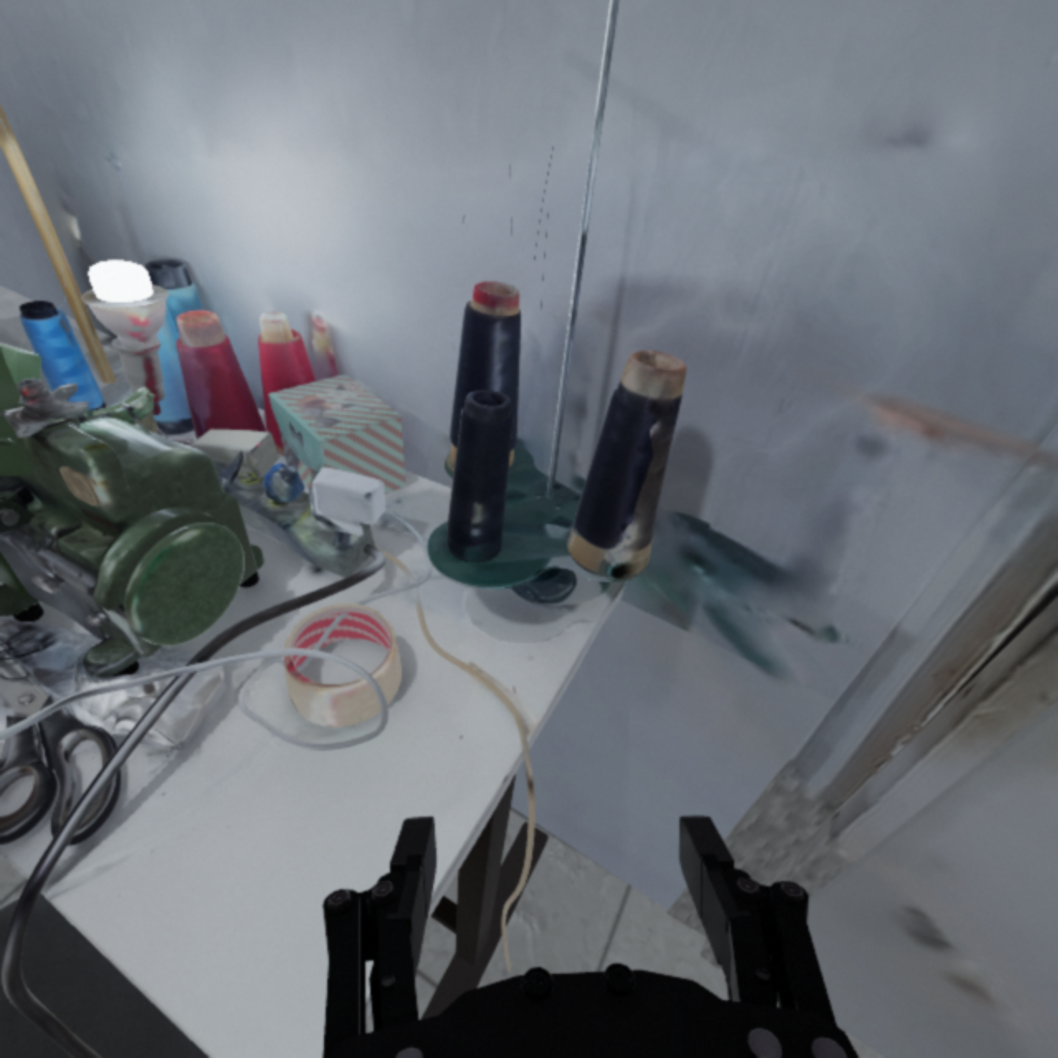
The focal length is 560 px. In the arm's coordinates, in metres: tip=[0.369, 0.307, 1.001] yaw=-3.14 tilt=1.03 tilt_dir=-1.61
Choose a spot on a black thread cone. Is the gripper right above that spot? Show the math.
Black thread cone: at (473, 462)
Where the gripper would land: below the image
Offset right in the image: about -0.039 m
Offset up in the image: about 0.283 m
Image right, in the arm's axes = (cos(yaw), sin(yaw)) = (cos(-3.14), sin(-3.14)) = (-1.000, -0.002)
Image up, in the arm's axes = (-sin(yaw), cos(yaw)) = (0.002, -1.000)
Move = offset right * image right + offset up * image up = -0.039 * (-1.000, -0.002) + 0.283 * (0.002, -1.000) = (0.040, -0.283) m
New position = tip + move = (0.369, 0.307) + (0.040, -0.283) = (0.409, 0.024) m
Distance to move = sqrt(0.040^2 + (-0.283)^2) = 0.286 m
Lined up (within 0.02 m)? 0.286 >= 0.02, so no
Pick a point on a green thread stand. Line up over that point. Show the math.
Green thread stand: at (531, 544)
Where the gripper would land: below the image
Offset right in the image: about 0.014 m
Offset up in the image: about 0.301 m
Image right, in the arm's axes = (cos(yaw), sin(yaw)) = (cos(-3.14), sin(-3.14)) = (-1.000, -0.002)
Image up, in the arm's axes = (-sin(yaw), cos(yaw)) = (0.002, -1.000)
Move = offset right * image right + offset up * image up = 0.014 * (-1.000, -0.002) + 0.301 * (0.002, -1.000) = (-0.013, -0.301) m
New position = tip + move = (0.369, 0.307) + (-0.013, -0.301) = (0.356, 0.006) m
Distance to move = sqrt((-0.013)^2 + (-0.301)^2) = 0.301 m
Lined up already (within 0.02 m)? 0.301 >= 0.02, so no
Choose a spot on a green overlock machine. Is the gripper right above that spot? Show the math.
Green overlock machine: at (118, 543)
Where the gripper would land: below the image
Offset right in the image: about -0.283 m
Offset up in the image: about 0.231 m
Image right, in the arm's axes = (cos(yaw), sin(yaw)) = (cos(-3.14), sin(-3.14)) = (-1.000, -0.002)
Image up, in the arm's axes = (-sin(yaw), cos(yaw)) = (0.002, -1.000)
Move = offset right * image right + offset up * image up = -0.283 * (-1.000, -0.002) + 0.231 * (0.002, -1.000) = (0.283, -0.230) m
New position = tip + move = (0.369, 0.307) + (0.283, -0.230) = (0.652, 0.077) m
Distance to move = sqrt(0.283^2 + (-0.230)^2) = 0.365 m
Lined up (within 0.02 m)? 0.365 >= 0.02, so no
